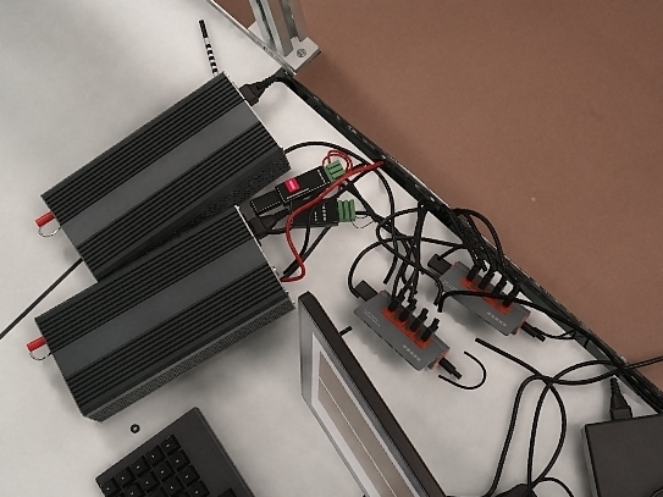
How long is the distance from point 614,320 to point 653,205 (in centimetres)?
13.6

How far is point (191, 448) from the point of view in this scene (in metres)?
1.048

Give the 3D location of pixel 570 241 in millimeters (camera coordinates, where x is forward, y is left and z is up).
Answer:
(1081, -257, 8)

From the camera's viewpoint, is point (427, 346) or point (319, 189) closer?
point (427, 346)

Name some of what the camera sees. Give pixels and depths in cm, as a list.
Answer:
- usb hub [489, 311]: 102.8 cm
- power supply [109, 198]: 109.8 cm
- power brick [623, 458]: 98.4 cm
- monitor [364, 426]: 70.3 cm

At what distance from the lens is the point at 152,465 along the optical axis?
105.2cm

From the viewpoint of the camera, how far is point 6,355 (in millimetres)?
1122

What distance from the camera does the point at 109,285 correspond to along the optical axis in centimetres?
106.9

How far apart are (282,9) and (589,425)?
549 millimetres

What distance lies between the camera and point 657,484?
3.196ft

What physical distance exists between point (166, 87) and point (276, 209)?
0.204 metres

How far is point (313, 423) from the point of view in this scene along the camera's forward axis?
1065 millimetres

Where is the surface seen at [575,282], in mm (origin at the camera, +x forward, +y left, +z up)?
(1067, -260, -36)

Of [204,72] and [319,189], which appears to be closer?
[319,189]

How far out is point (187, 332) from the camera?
1.045 metres

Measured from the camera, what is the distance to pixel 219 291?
3.456 feet

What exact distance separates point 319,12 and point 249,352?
407 mm

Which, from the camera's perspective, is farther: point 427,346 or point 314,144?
point 314,144
